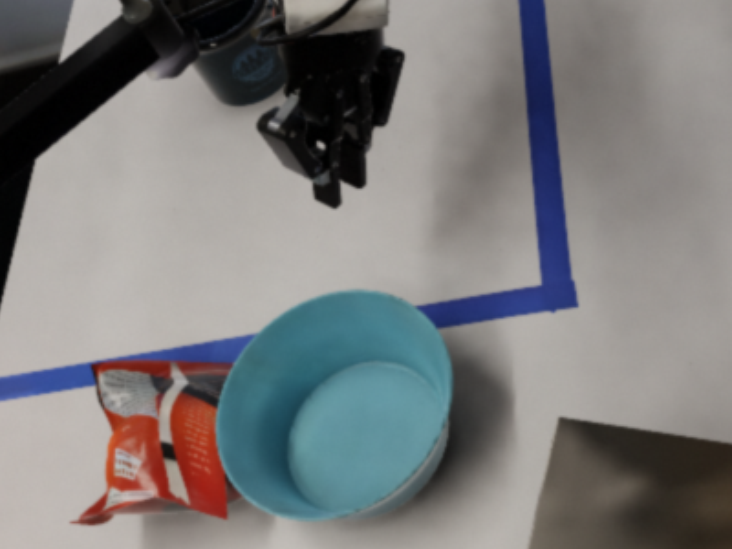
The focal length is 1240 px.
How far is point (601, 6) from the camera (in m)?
1.10
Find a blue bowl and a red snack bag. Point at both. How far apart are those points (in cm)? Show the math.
Blue bowl: at (299, 441), depth: about 93.0 cm
Red snack bag: at (158, 447), depth: about 87.3 cm
Gap across the image: about 9.6 cm
Depth gap = 93.0 - 87.3 = 5.7 cm
Straight-line distance = sqrt(gap across the image^2 + depth gap^2) = sqrt(9.6^2 + 5.7^2) = 11.2 cm
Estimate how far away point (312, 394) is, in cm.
95.1
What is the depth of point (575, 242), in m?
0.96
